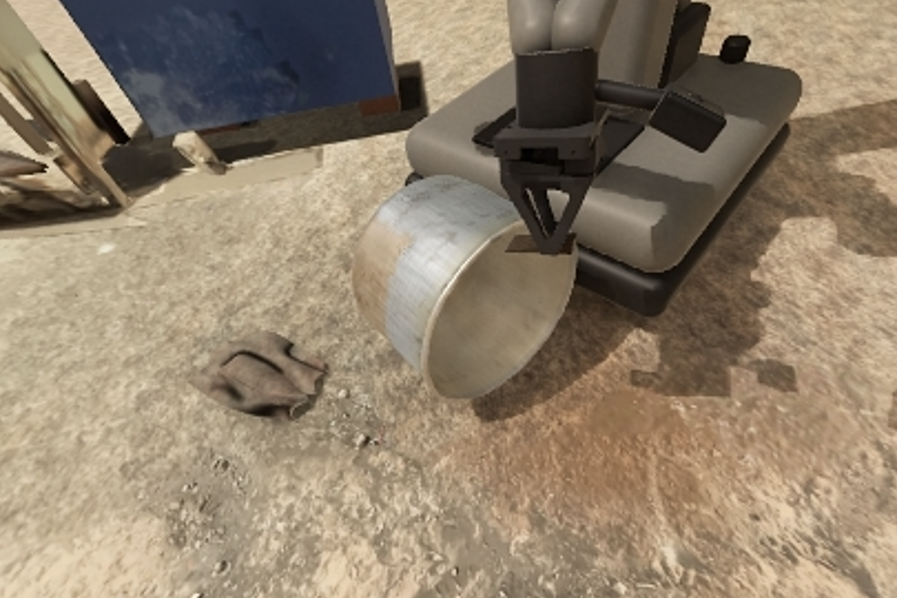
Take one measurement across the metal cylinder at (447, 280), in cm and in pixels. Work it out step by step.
True size ≈ 29.4 cm
Endpoints: (365, 223), (540, 346)
Apparent size = √((540 - 365)² + (346 - 223)²) = 214 px
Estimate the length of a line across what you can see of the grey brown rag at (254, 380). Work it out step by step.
True size ≈ 13.6 cm
Endpoints: (239, 411), (277, 334)
Apparent size = √((277 - 239)² + (411 - 334)²) = 86 px
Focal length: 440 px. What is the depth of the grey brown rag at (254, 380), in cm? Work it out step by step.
Distance from the camera = focal length · true size / apparent size = 440 · 13.6 / 86 = 69.6 cm
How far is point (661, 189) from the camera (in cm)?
54.5
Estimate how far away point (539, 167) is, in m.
0.311
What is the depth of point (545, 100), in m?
0.294
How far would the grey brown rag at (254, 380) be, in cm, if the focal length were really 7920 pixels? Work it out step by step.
Distance from the camera = focal length · true size / apparent size = 7920 · 13.6 / 86 = 1252.5 cm
